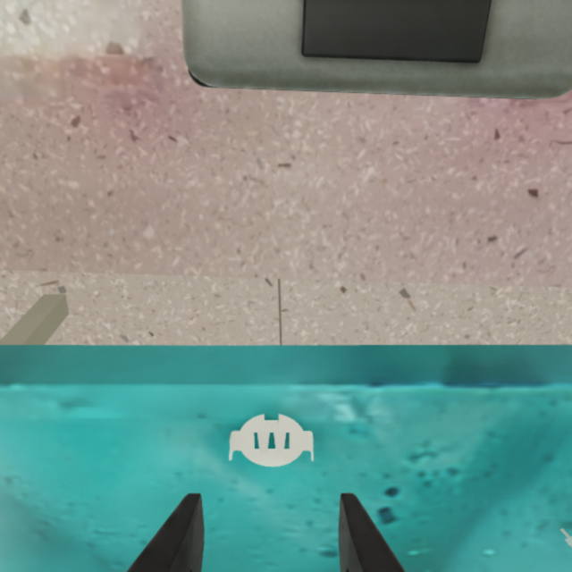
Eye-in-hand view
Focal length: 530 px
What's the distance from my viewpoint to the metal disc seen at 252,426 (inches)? 5.4
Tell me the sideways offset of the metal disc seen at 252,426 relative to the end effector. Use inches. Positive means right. -0.2
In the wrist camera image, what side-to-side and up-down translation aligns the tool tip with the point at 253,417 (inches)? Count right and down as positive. [-0.2, -0.4]
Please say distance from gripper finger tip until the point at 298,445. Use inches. 0.9
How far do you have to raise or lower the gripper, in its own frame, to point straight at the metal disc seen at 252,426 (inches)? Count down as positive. -0.3
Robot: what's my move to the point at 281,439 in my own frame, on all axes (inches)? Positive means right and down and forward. [0.1, -0.1, 0.8]
